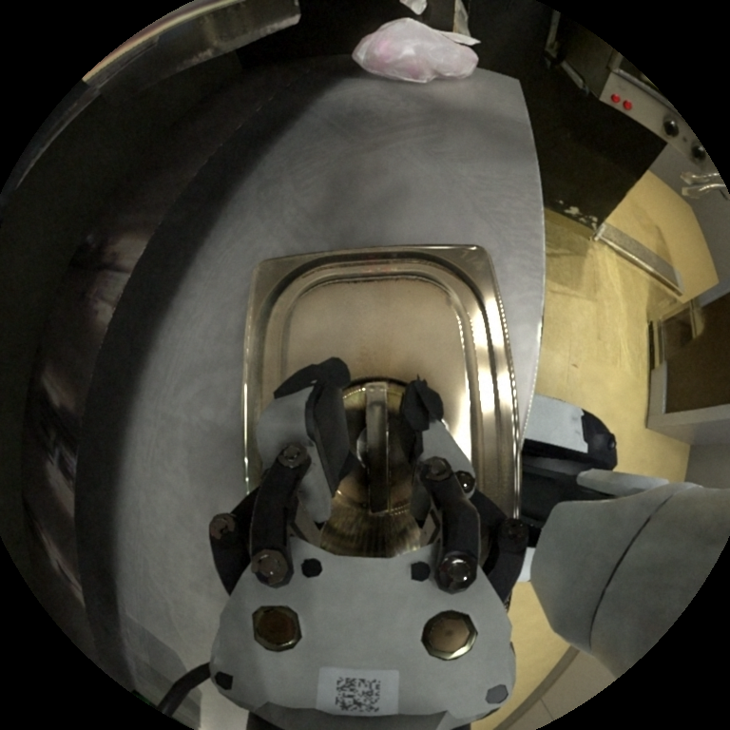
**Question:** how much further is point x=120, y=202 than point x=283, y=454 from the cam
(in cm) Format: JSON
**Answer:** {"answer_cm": 19}

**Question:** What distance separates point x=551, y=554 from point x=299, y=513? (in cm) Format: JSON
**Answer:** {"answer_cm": 37}

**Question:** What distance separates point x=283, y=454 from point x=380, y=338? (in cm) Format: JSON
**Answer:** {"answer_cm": 9}

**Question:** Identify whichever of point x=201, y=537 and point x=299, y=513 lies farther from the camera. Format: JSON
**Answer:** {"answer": "point x=201, y=537"}

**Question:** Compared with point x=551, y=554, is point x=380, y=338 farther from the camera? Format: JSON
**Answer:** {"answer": false}

